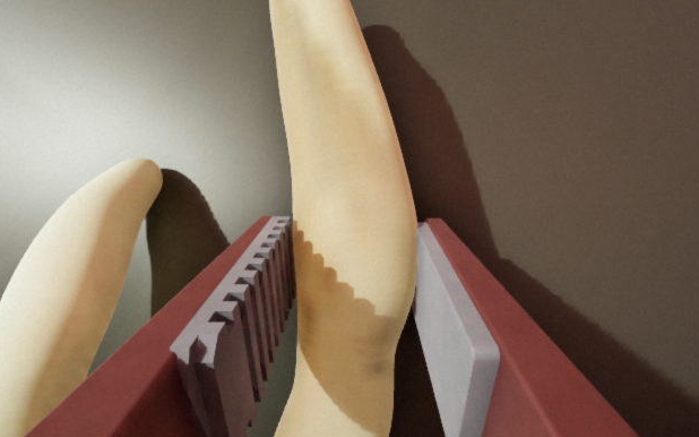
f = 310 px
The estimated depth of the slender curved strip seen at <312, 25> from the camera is 69 millimeters.
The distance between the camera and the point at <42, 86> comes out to 113 millimeters.
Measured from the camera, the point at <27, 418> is 65 millimeters away.
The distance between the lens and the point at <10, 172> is 110 millimeters.
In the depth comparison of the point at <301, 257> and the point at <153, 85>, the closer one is the point at <301, 257>.
